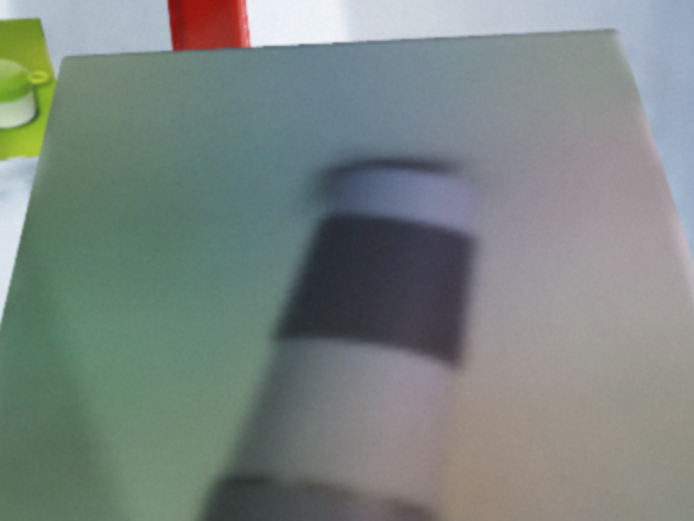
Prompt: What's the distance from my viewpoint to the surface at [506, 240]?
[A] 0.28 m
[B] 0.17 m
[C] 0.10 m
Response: [C] 0.10 m

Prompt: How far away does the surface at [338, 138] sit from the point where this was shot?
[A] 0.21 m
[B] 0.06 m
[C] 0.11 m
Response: [C] 0.11 m

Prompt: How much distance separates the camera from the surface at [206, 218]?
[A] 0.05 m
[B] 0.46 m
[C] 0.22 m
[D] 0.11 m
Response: [D] 0.11 m

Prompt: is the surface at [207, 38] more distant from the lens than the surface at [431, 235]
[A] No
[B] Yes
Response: [B] Yes

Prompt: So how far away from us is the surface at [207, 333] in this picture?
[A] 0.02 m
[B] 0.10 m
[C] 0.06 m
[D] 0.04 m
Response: [B] 0.10 m

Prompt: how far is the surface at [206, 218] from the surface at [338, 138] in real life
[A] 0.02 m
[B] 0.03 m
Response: [A] 0.02 m

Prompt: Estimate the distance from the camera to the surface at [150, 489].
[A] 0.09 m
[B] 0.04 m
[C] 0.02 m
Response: [A] 0.09 m

